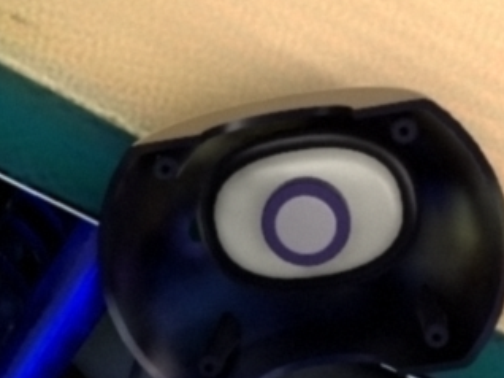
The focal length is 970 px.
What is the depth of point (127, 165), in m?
0.20
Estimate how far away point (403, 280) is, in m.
0.23
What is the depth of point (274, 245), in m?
0.22
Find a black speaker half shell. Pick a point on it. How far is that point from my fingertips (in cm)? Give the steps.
Where the fingertips would meet: at (300, 292), depth ≈ 11.8 cm
Black speaker half shell: at (324, 189), depth ≈ 21.8 cm
Forward = object depth - fingertip depth = 21.8 - 11.8 = 10.0 cm
Right of the fingertips ≈ 0.5 cm
Down from the fingertips ≈ -0.8 cm
Distance = √(forward² + right² + down²) = √(10.0² + 0.5² + (-0.8)²) = 10.0 cm
